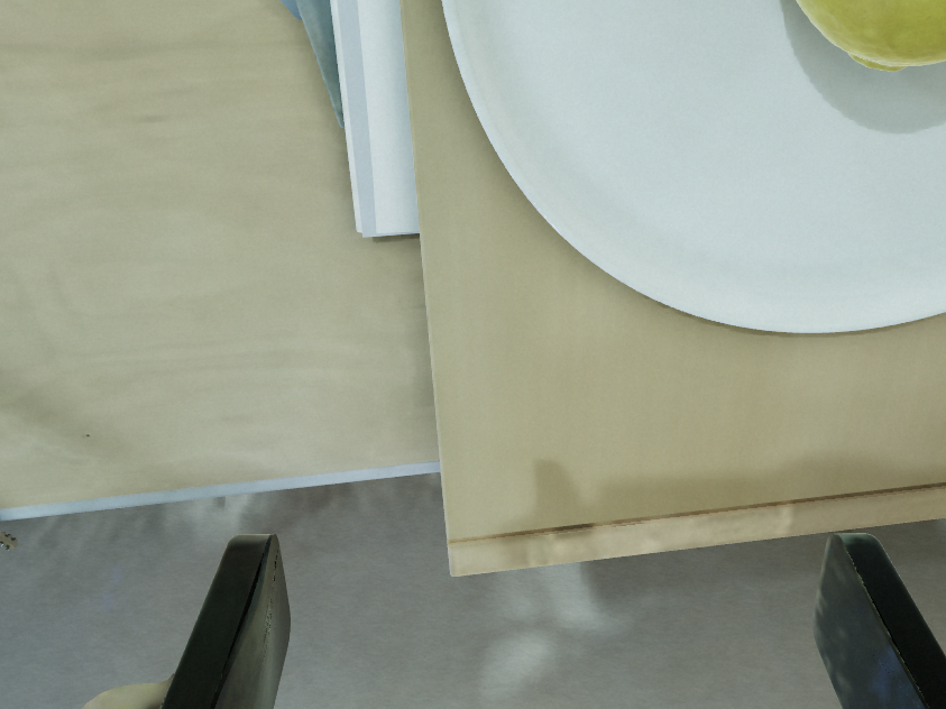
Relative to the end effector, point (914,52) falls on the right.
For the TCP to aim directly at point (609,84), the required in-plane correction is 22 mm right and 48 mm up.
Measured at the fingertips, my distance to point (627,240) is 141 mm.
The approach depth from the fingertips to point (609,84) is about 135 mm.
In the gripper frame, the vertical correction needed to align with point (914,52) is 65 mm up.
